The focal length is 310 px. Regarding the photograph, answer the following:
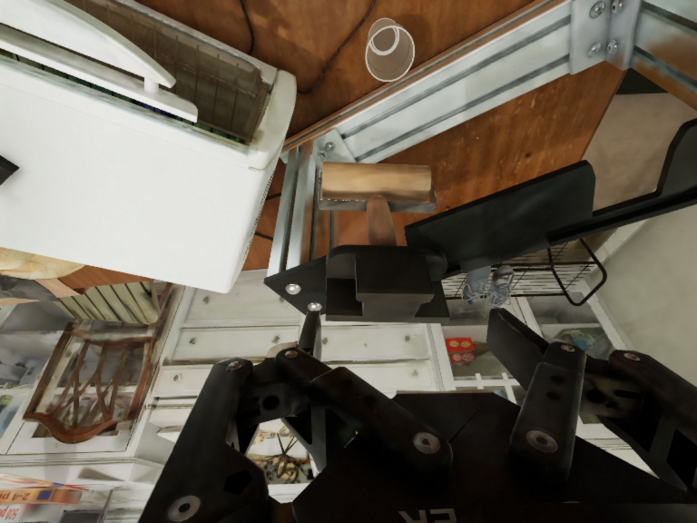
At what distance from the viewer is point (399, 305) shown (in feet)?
0.776

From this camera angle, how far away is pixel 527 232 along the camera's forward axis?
0.804ft

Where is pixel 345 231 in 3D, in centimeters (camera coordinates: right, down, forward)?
(-0.6, -6.0, 61.4)

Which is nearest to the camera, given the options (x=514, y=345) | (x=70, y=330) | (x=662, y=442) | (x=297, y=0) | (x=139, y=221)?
(x=662, y=442)

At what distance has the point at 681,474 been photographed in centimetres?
8.6

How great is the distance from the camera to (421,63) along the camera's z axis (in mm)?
388

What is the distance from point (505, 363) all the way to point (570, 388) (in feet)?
0.193

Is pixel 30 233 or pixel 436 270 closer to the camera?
pixel 436 270

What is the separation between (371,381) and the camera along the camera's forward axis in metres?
1.504

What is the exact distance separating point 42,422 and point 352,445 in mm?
1869

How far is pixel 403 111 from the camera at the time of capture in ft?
1.297

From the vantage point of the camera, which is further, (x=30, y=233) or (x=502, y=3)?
(x=502, y=3)

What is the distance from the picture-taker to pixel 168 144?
24.7 centimetres

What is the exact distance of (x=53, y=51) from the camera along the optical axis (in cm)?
20.9

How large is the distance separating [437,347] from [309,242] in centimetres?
151.7

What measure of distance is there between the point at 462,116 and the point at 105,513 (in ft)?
6.770

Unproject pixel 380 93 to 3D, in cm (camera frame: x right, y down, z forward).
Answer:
(4.1, -21.6, 40.0)
